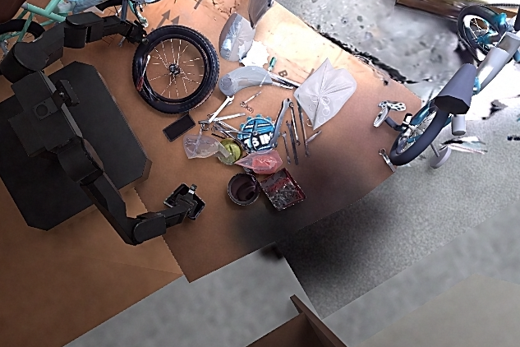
How far apart, point to point, are the translucent plastic bag located at (x=232, y=80) and the small bicycle located at (x=447, y=104)? Tell me briefly.
Close to 0.9 meters.
Does the black bicycle wheel located at (x=209, y=82) measure less than 0.33 meters from side to side?
no
From where this photo was taken, how far away is the translucent plastic bag located at (x=232, y=80)? Tell me briefly.
2.2 meters, roughly.
The small bicycle located at (x=447, y=104) and the translucent bag located at (x=200, y=146): which of them is farther from the lens? Tell me briefly.
It's the translucent bag.
Tell me the distance from the viewpoint to the black bicycle wheel located at (x=209, y=82). Tell me briefly.
2.2 meters.
